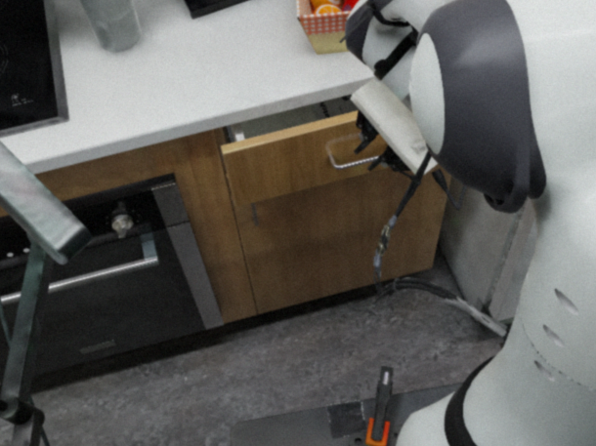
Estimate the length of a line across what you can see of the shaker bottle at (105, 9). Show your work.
Real span ~ 7.9 cm
Edge pixels: (86, 15), (132, 1)
Apparent span = sqrt((132 - 86)**2 + (15 - 1)**2) = 48 px
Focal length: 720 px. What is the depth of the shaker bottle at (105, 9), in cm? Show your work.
Distance = focal length * real span / apparent span = 720 * 7.9 / 48 = 118.5 cm
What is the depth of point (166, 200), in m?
1.271
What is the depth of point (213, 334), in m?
1.892
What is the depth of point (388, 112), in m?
0.877
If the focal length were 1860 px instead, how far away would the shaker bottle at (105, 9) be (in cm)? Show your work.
Distance = focal length * real span / apparent span = 1860 * 7.9 / 48 = 306.1 cm
